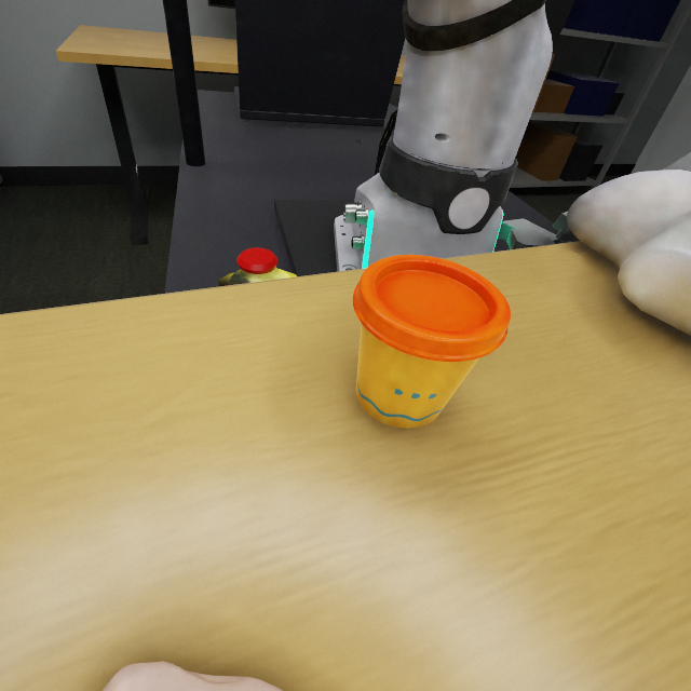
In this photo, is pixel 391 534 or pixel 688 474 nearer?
pixel 391 534

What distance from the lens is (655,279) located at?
21.5 centimetres

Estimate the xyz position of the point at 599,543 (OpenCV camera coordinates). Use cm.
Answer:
(8.4, 6.6, 13.4)

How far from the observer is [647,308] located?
232 millimetres

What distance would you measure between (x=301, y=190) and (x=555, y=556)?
0.64 meters

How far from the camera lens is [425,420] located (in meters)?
0.16

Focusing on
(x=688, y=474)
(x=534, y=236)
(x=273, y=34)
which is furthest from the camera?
(x=273, y=34)

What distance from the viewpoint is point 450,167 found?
1.070 ft

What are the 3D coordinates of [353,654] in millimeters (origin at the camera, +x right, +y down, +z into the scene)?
(2, 80, 104)

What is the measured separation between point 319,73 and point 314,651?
1058mm

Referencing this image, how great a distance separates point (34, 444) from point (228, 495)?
70 millimetres

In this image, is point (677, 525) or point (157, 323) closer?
point (677, 525)

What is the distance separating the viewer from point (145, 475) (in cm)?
13.4

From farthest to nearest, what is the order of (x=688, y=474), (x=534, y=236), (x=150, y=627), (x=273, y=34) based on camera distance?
1. (x=273, y=34)
2. (x=534, y=236)
3. (x=688, y=474)
4. (x=150, y=627)

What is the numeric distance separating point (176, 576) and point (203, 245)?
0.45m

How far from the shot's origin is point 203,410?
156 millimetres

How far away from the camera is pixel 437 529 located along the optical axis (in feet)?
0.43

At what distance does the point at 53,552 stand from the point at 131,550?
0.02 m

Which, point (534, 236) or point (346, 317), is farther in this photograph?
point (534, 236)

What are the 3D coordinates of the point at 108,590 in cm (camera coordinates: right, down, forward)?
(-6.4, 6.6, 10.9)

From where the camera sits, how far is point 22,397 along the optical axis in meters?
0.15

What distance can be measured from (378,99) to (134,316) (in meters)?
1.00

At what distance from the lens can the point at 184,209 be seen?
0.57 m
